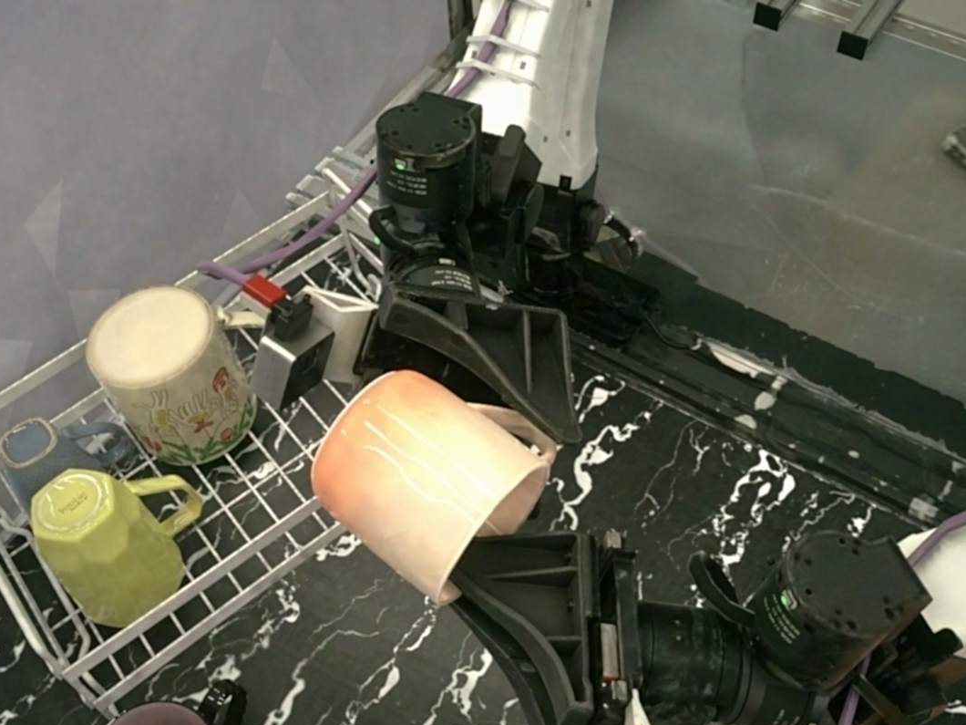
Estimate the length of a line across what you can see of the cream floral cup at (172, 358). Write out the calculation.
Physical span ≈ 14.4 cm
Edge pixels: (162, 461), (180, 286)
Span in the image = sqrt((180 - 162)^2 + (461 - 286)^2) = 176 px
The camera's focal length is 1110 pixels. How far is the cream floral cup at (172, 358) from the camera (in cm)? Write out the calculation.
Distance from the camera = focal length * physical span / span in the image = 1110 * 14.4 / 176 = 90.8 cm
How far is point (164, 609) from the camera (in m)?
0.771
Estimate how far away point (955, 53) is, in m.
1.209
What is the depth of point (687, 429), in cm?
95.8
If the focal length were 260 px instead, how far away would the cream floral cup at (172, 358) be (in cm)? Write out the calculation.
Distance from the camera = focal length * physical span / span in the image = 260 * 14.4 / 176 = 21.3 cm
